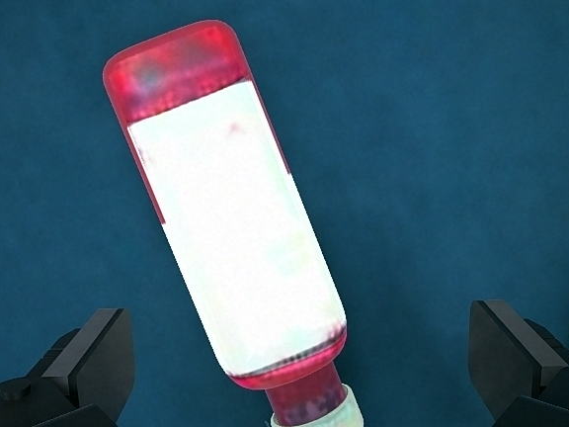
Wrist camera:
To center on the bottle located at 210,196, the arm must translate left.
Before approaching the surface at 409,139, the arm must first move 6 cm right and 4 cm up.
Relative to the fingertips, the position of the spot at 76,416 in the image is lower.
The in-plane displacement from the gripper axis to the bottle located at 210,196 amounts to 3 cm left and 2 cm up.
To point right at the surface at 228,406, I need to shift 3 cm left and 10 cm down.
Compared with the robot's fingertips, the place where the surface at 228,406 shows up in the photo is lower.
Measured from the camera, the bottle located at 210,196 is 23 cm away.
